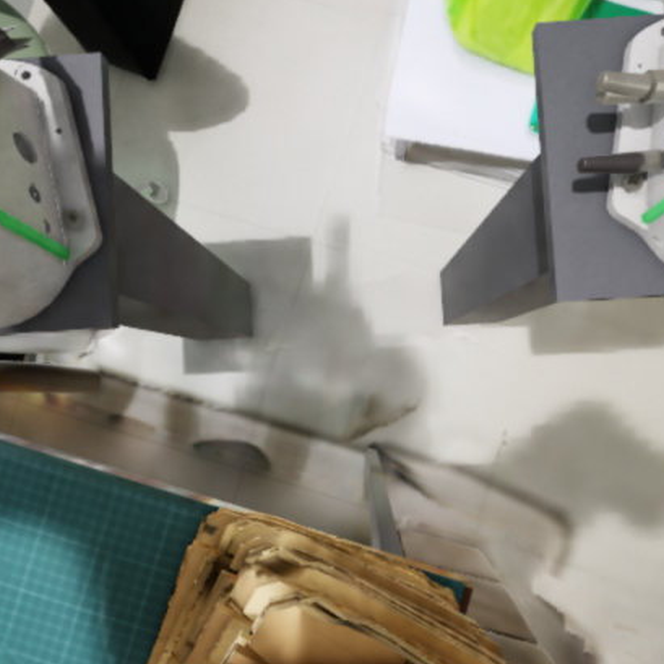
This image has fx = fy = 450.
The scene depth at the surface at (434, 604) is 312 mm.
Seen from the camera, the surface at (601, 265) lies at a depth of 367 mm.
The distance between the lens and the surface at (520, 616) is 756 mm.
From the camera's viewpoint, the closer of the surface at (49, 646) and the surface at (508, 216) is the surface at (49, 646).
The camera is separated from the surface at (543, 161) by 385 mm.
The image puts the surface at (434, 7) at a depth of 1000 mm.
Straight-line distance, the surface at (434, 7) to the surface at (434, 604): 1131 mm.
